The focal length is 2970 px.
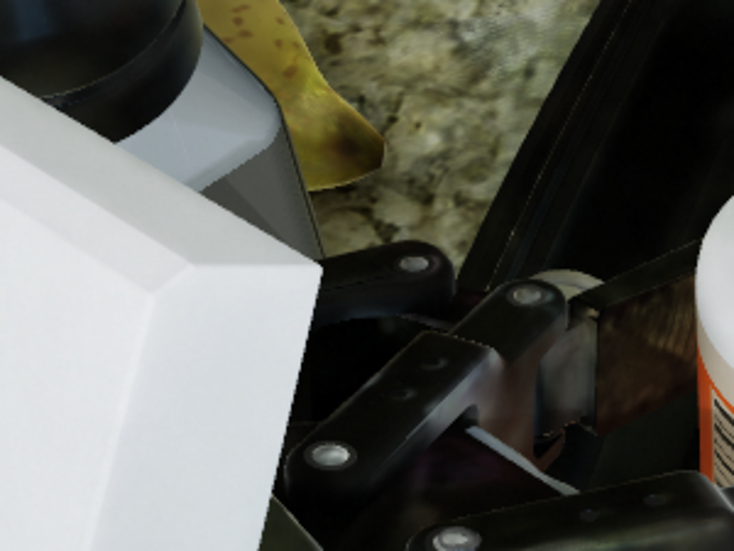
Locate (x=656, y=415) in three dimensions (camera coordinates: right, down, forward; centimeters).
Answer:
(5.9, 2.8, 60.1)

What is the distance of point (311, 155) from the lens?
0.637 meters

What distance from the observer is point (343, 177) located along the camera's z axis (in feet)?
2.101

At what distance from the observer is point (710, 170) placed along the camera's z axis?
25.09 inches

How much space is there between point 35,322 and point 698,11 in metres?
0.374

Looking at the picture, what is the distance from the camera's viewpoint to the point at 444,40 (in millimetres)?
677

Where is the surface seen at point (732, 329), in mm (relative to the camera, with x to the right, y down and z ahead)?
(52, 8, 417)

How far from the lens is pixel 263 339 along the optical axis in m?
0.271

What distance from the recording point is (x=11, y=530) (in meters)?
0.275

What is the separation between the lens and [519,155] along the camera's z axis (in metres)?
0.593

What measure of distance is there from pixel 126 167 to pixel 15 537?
0.038 metres

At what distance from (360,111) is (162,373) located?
40.6 cm

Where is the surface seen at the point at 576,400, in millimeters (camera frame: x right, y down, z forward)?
(31, 19, 441)

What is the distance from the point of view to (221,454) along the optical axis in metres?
0.273

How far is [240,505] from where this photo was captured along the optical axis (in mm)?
278
